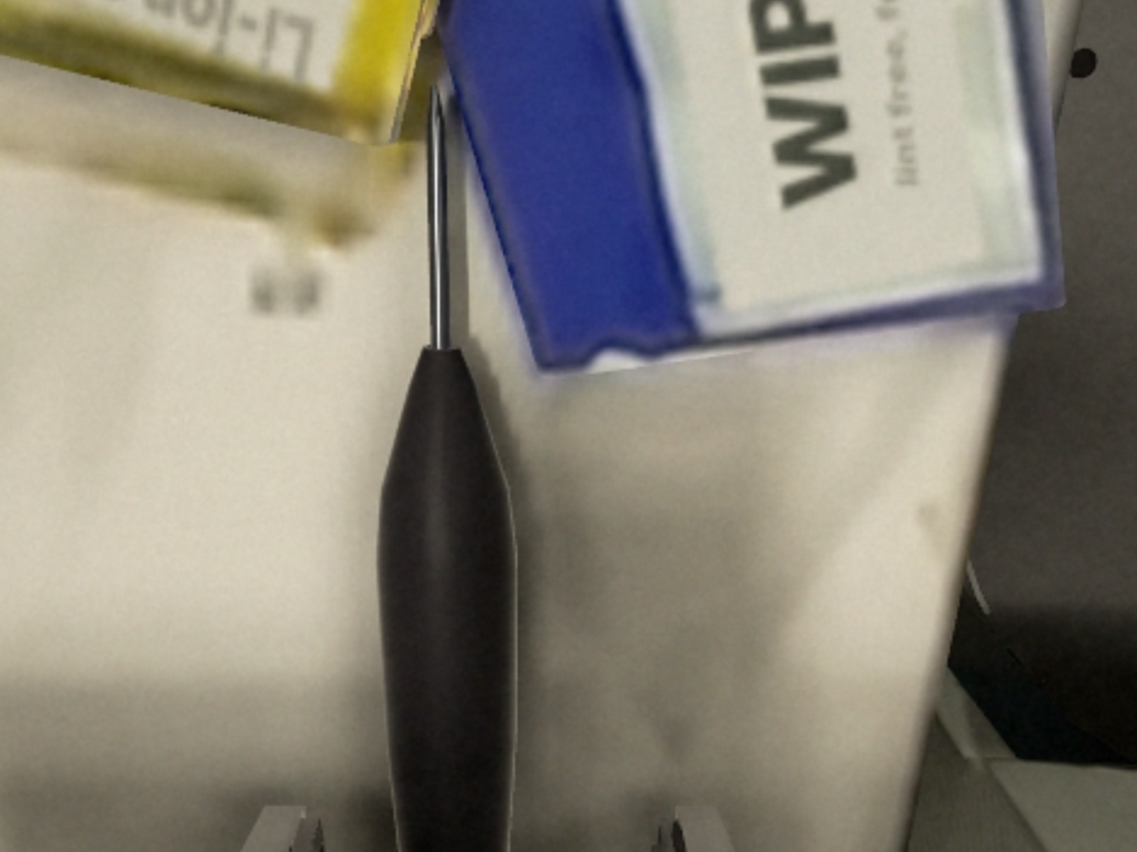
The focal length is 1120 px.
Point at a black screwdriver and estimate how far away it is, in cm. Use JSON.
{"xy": [431, 532], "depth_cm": 10.6}
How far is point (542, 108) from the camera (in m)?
0.10
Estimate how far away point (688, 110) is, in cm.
10.4
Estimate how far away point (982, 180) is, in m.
0.10
